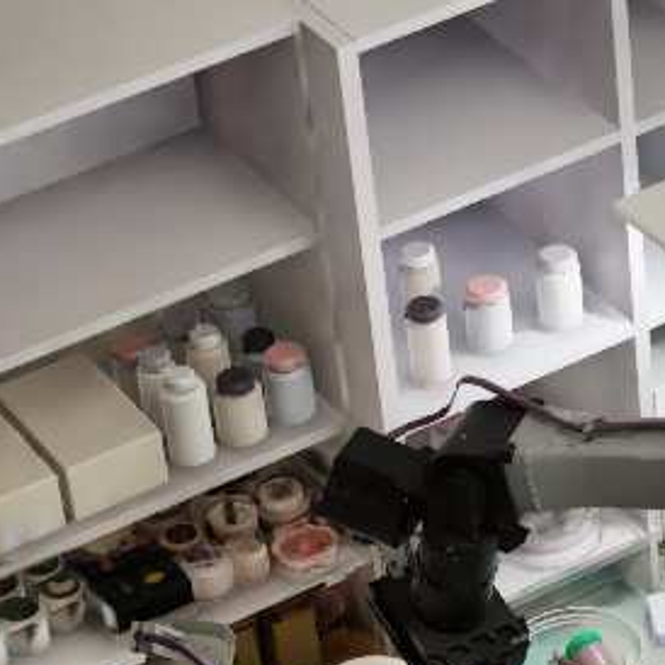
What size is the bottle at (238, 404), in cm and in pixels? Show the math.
Real size ≈ 6.2 cm
Opposite edges: (232, 366), (245, 446)
Size in pixels = √((245 - 232)² + (446 - 366)²) = 81 px
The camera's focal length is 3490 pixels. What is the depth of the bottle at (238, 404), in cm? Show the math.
Depth = focal length · real size / size in pixels = 3490 · 6.2 / 81 = 267.1 cm
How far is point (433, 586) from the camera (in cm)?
246.2
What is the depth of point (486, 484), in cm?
236.8
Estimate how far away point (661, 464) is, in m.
2.310
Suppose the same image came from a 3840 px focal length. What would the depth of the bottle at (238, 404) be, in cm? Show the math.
Depth = focal length · real size / size in pixels = 3840 · 6.2 / 81 = 293.9 cm
